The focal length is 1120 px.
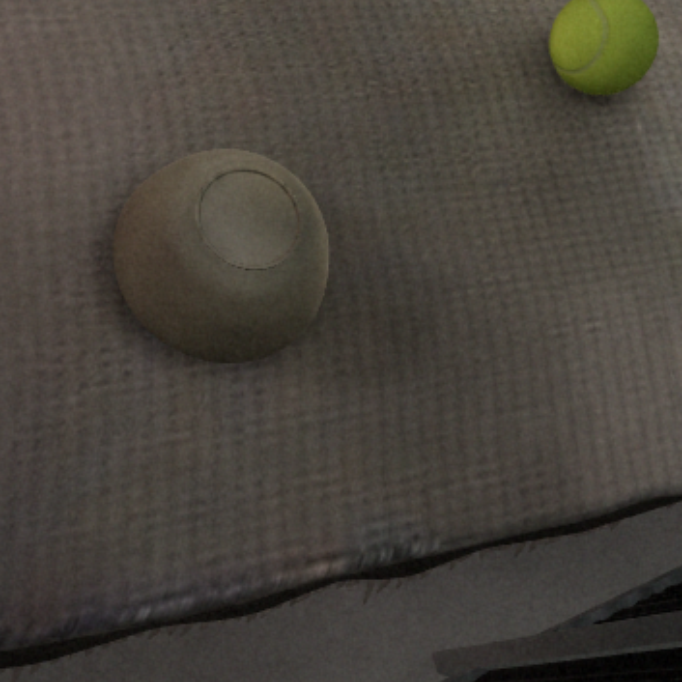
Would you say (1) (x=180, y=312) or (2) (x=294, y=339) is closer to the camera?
(1) (x=180, y=312)

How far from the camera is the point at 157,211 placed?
1.801ft

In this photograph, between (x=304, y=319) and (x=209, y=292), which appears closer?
(x=209, y=292)

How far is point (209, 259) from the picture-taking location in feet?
1.764

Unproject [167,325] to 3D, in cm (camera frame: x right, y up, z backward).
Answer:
(-8.8, 0.8, -56.2)

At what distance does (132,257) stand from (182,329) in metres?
0.044

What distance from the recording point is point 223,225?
543 millimetres

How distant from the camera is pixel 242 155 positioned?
0.566 m

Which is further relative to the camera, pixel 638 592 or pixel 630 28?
pixel 638 592

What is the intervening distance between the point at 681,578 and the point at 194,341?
93.5cm

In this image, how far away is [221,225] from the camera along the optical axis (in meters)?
0.543

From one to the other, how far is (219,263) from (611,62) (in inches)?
11.33

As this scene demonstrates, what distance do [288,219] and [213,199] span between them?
0.039m

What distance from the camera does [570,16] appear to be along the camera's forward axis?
26.57 inches

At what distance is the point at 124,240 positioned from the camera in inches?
22.30

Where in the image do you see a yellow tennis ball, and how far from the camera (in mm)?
[609, 35], 663 mm

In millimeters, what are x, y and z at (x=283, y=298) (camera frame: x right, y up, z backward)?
(-29, 21, -556)

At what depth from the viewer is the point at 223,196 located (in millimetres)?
548
